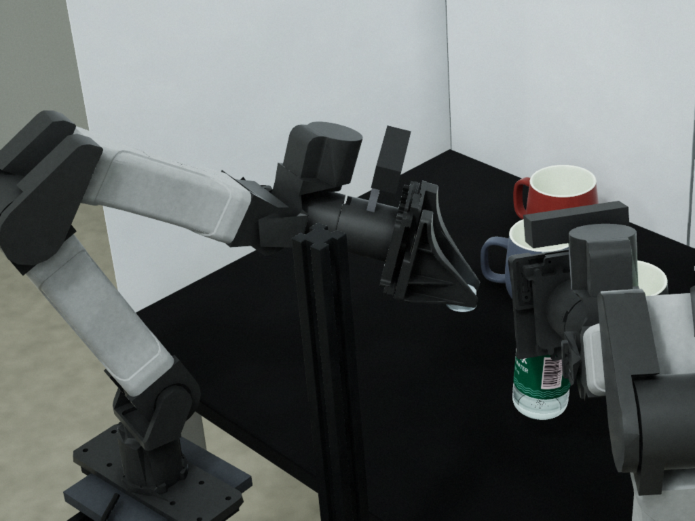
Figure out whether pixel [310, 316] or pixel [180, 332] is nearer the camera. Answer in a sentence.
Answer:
It's pixel [310, 316].
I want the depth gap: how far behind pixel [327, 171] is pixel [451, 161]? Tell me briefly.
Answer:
Around 0.61 meters deeper.
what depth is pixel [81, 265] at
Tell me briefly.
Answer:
1.36 meters or so.
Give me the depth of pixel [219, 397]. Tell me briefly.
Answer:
About 1.65 meters.
